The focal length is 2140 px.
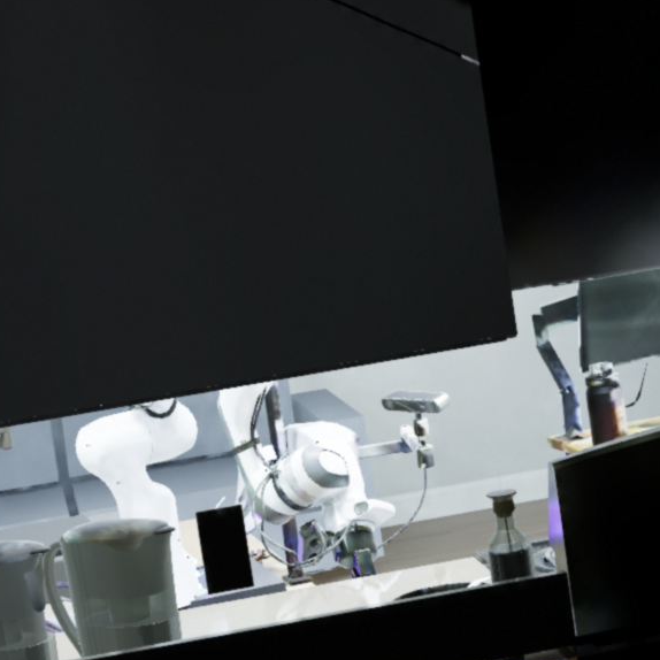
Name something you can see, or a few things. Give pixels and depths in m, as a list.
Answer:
- bottle (511,545): 3.008 m

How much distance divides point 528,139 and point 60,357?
70.8 centimetres

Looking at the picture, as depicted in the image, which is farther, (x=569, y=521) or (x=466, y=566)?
(x=466, y=566)

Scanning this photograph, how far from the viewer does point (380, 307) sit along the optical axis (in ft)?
9.572

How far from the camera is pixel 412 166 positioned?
290.8 centimetres

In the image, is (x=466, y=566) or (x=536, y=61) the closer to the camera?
(x=536, y=61)

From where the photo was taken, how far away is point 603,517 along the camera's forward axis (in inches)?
118.89

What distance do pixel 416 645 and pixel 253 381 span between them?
1.427 ft

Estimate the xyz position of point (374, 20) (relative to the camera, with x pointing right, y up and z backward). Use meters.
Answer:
(0.060, 0.418, -2.883)

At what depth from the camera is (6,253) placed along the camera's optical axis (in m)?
2.830

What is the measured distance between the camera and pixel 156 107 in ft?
9.336

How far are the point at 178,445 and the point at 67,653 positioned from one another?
84.3 cm

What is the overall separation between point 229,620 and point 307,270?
2.562ft

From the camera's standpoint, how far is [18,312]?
9.314 feet

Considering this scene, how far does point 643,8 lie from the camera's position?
9.716ft

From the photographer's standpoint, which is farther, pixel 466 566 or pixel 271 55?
pixel 466 566

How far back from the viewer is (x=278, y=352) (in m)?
2.900

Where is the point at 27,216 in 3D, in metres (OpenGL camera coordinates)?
(-0.402, 0.150, -2.830)
